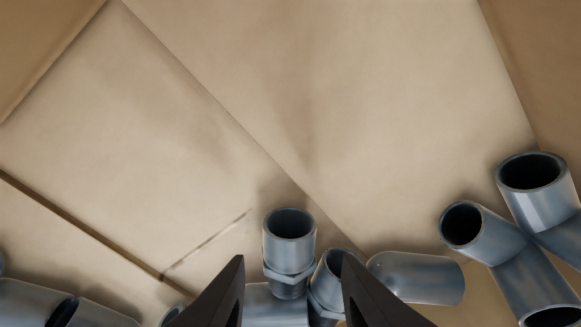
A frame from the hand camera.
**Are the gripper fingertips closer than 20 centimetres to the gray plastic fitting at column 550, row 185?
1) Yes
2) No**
1

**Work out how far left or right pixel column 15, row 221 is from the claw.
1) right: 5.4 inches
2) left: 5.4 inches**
2

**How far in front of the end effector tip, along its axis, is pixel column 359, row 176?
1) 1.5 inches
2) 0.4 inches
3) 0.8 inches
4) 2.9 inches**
1

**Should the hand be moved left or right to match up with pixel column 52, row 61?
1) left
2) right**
1

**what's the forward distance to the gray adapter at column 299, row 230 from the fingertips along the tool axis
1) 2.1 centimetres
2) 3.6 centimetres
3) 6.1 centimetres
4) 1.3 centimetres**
2

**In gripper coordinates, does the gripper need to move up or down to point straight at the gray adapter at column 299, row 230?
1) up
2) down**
2

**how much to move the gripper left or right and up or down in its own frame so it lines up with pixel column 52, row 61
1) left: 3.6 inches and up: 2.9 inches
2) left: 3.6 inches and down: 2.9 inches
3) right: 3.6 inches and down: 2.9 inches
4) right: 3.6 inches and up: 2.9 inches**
1

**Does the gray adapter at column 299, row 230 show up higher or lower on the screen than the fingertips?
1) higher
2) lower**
1

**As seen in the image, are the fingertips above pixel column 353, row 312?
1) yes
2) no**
1

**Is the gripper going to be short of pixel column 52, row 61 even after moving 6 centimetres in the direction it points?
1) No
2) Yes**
1

